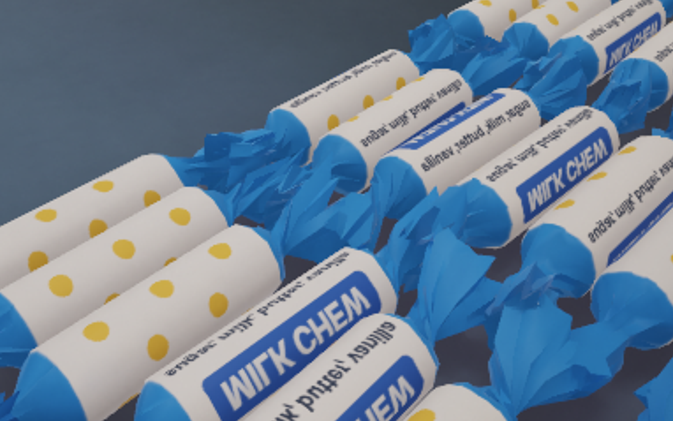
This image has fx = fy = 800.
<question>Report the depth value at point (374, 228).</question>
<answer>approximately 4.9 inches</answer>
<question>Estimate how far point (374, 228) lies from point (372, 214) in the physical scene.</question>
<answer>approximately 0.1 inches</answer>
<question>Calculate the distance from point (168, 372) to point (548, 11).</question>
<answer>approximately 5.1 inches</answer>
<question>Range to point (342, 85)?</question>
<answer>approximately 6.0 inches</answer>
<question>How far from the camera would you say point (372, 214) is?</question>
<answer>approximately 4.9 inches</answer>
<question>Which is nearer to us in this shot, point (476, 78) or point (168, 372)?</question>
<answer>point (168, 372)</answer>
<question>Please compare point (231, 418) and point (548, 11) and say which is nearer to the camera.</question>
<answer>point (231, 418)</answer>
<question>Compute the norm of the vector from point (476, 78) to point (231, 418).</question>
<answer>approximately 3.9 inches</answer>
